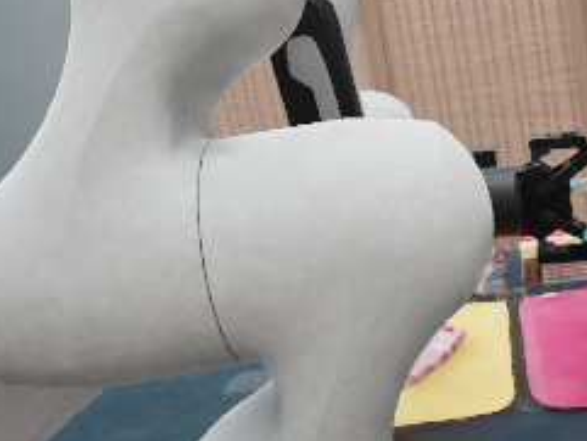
* **the pink mat at pixel [551, 364] distance to camera:** 88 cm
* **estimated depth of pixel [64, 115]:** 37 cm
* **camera depth of pixel [305, 410]:** 36 cm
* **sensor-to-pixel [161, 115] distance:** 37 cm
* **pixel [42, 274] distance from lens:** 36 cm
* **Euclidean distance pixel [64, 115] to the pink mat at pixel [551, 364]:** 69 cm
* **depth to pixel [573, 118]:** 159 cm
* **est. distance pixel [161, 115] to pixel [454, 249]:** 14 cm
